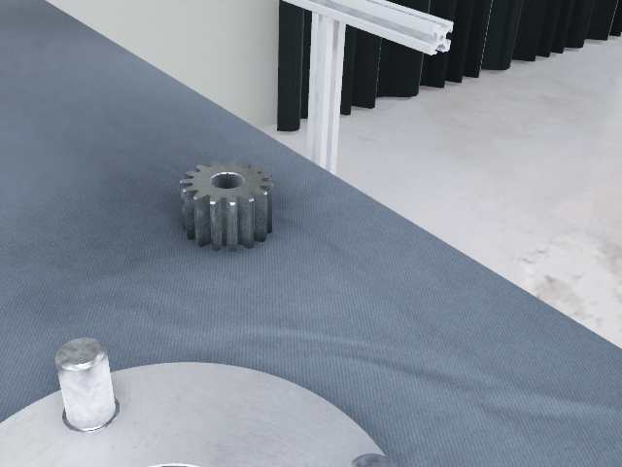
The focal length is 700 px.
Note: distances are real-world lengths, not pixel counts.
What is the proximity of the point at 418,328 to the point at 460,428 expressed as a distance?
0.051 metres

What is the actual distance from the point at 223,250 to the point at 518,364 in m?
0.135

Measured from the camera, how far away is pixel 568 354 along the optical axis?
0.264 meters

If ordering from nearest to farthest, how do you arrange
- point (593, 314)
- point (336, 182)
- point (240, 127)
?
1. point (336, 182)
2. point (240, 127)
3. point (593, 314)

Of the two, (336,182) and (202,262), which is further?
(336,182)

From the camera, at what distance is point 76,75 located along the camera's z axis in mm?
493

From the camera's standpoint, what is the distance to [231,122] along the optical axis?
435 millimetres

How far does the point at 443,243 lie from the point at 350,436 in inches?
5.30

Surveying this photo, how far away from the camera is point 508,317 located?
28.1cm

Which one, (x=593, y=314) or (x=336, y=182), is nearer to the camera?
(x=336, y=182)

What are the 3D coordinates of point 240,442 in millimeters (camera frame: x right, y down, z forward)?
(-21, 63, 211)

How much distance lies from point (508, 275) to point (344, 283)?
5.585 ft

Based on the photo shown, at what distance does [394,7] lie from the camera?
1.006 metres

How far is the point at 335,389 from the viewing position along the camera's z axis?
0.243 meters

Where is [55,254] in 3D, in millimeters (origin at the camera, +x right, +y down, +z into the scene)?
(-112, 9, 306)

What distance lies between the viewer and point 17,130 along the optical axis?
411 mm

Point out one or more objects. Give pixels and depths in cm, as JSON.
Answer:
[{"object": "metal gear", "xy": [234, 197], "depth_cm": 30.3}]

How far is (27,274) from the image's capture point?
29.2 centimetres
